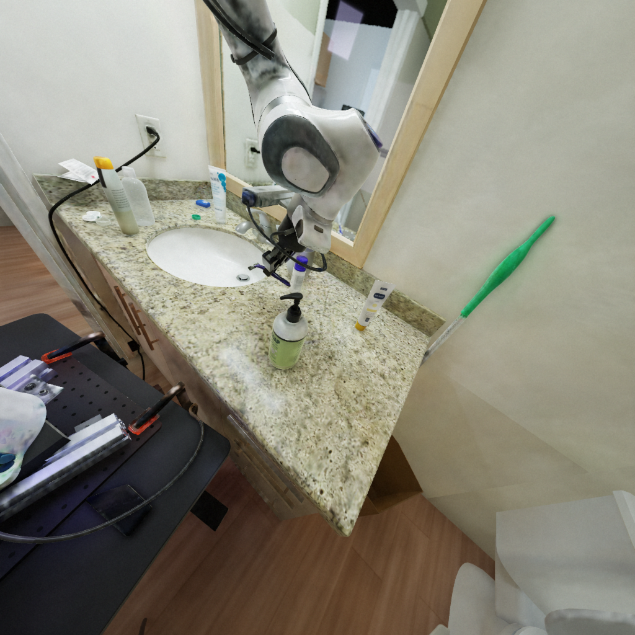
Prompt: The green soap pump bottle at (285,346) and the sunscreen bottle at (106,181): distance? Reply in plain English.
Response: 66.7 centimeters or so.

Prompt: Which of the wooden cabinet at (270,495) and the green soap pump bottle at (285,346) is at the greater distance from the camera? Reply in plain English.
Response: That would be the wooden cabinet.

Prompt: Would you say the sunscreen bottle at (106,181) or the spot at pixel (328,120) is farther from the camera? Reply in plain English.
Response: I'd go with the sunscreen bottle at (106,181).

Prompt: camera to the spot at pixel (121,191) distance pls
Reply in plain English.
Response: Roughly 56.1 centimeters from the viewpoint.

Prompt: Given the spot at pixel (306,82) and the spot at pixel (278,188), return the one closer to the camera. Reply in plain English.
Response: Going with the spot at pixel (278,188).

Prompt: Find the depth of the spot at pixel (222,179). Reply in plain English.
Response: I'd estimate 74.0 centimeters.

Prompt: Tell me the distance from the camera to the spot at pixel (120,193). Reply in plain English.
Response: I'd estimate 56.1 centimeters.

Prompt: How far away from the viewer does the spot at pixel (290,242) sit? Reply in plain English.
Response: About 41.7 centimeters from the camera.

